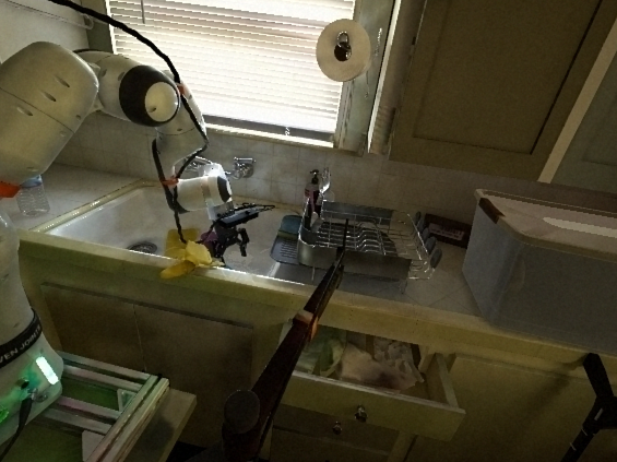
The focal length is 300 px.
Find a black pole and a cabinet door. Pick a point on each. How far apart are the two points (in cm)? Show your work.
Black pole: at (602, 415), depth: about 65.1 cm
Cabinet door: at (470, 62), depth: about 69.5 cm
Difference in the image plane: about 84.5 cm
Depth difference = 69.5 - 65.1 = 4.4 cm
Total distance = sqrt(difference in the image plane^2 + depth difference^2) = sqrt(84.5^2 + 4.4^2) = 84.6 cm
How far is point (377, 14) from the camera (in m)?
0.965
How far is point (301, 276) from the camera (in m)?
0.840
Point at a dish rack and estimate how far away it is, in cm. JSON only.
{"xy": [368, 259], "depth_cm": 76.9}
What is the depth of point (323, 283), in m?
0.455
